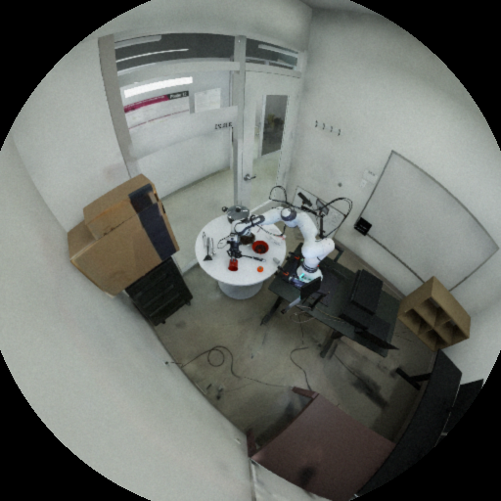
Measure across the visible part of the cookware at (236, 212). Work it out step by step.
True size: about 23.9 cm
Edge pixels: (227, 212), (249, 212)
Size in the image = 249 - 227 = 22 px
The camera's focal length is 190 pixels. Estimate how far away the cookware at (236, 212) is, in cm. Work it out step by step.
Distance = focal length * true size / size in the image = 190 * 23.9 / 22 = 206.4 cm
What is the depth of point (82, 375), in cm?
35.3
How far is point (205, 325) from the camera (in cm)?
201.4
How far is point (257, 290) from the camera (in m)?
2.307
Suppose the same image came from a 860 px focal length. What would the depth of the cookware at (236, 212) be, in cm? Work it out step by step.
Distance = focal length * true size / size in the image = 860 * 23.9 / 22 = 934.3 cm
